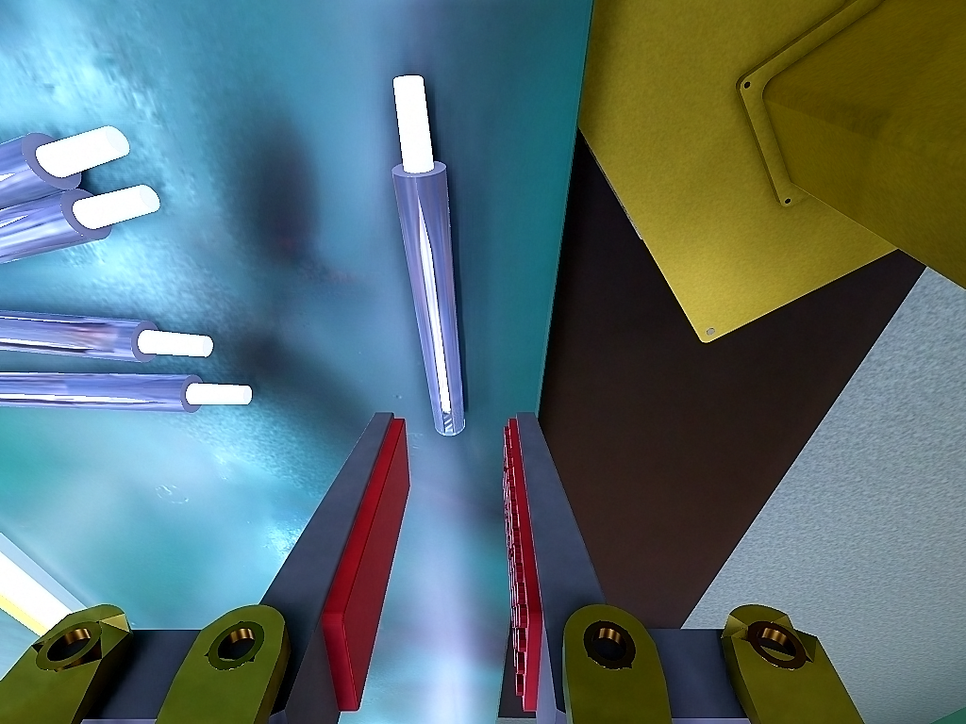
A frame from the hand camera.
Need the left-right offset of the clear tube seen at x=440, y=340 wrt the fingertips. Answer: 0.3 inches left
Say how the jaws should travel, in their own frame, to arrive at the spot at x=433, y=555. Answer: 0.9 inches left / 6.1 inches down / 4.7 inches forward
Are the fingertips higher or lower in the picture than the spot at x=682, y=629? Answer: higher
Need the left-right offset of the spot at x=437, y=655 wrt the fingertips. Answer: 1.2 inches left
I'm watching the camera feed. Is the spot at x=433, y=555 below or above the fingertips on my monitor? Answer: below
